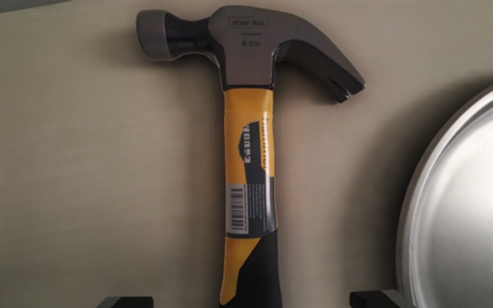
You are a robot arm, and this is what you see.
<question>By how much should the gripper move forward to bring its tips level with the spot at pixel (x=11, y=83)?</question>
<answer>around 4cm</answer>
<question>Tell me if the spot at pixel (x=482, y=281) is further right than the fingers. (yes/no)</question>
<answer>yes</answer>
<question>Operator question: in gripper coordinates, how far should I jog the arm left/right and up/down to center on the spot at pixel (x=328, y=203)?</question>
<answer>4cm right, then 3cm up</answer>
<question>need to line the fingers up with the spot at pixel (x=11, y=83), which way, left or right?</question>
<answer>left</answer>
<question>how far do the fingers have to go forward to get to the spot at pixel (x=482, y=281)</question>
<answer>around 4cm</answer>
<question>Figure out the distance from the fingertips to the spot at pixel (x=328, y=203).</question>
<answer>around 7cm</answer>
